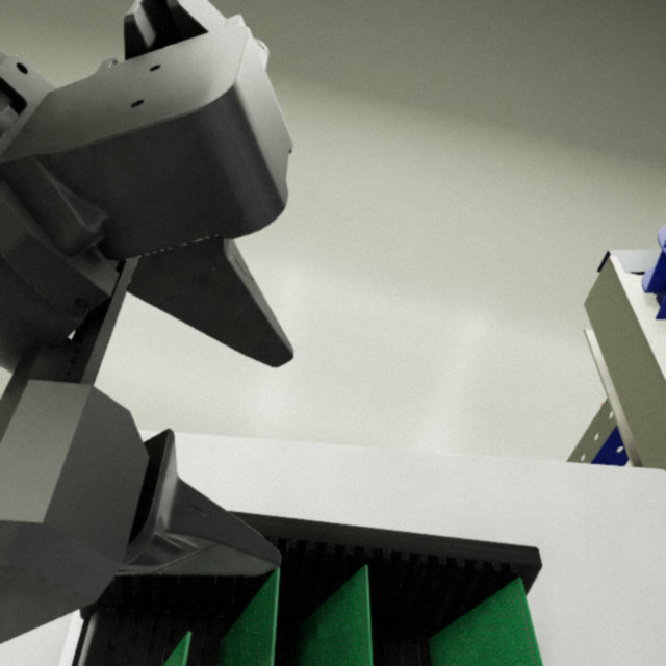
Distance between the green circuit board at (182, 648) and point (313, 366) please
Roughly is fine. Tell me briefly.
About 1.4 meters.
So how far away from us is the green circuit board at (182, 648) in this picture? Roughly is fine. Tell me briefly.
Estimated at 0.3 meters.
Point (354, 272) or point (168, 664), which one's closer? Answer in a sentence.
It's point (168, 664).
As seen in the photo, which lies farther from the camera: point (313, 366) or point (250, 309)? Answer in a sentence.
Point (313, 366) is the farther one.
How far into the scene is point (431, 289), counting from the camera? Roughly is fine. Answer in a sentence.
Point (431, 289) sits about 2.1 meters away.
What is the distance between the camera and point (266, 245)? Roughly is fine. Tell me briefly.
About 2.1 meters.
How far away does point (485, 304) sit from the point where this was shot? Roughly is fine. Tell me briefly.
About 2.0 meters from the camera.
